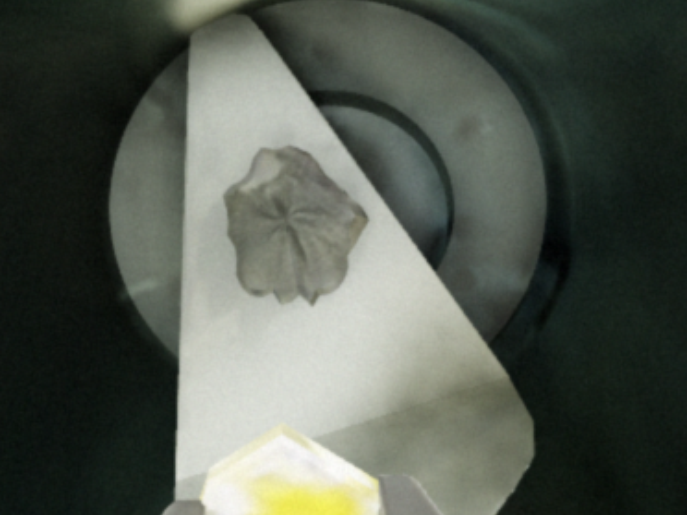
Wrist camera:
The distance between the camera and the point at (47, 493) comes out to 9.5 in.
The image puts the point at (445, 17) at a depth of 10.3 in.
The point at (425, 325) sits 9.0 in from the camera.
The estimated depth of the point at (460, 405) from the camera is 8.6 in.
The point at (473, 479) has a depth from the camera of 8.0 in.
